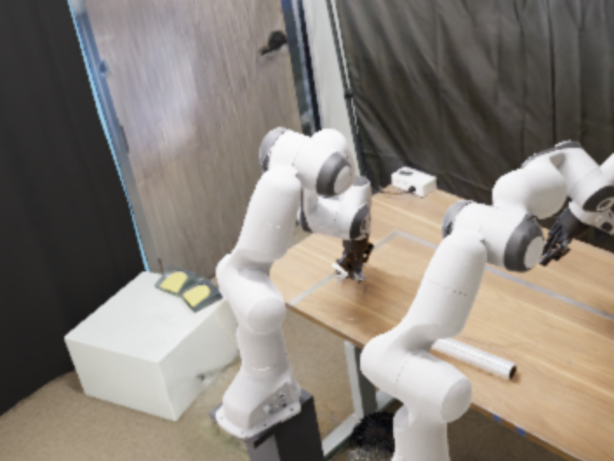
Not the pixel distance, the real one: how far is point (258,230) from point (520,322)?
0.83 m
camera to the dark grey yellow-padded slab at (180,284) longer than camera to point (588,273)? Answer yes or no.
yes
How far is the whitish-grey tube at (463,350) from where the picture was taken?
2.31 m
Report the depth value at point (176,124).
3.96 m
Say how far the whitish-grey tube at (463,350) is from the dark grey yellow-padded slab at (180,284).
1.73 m
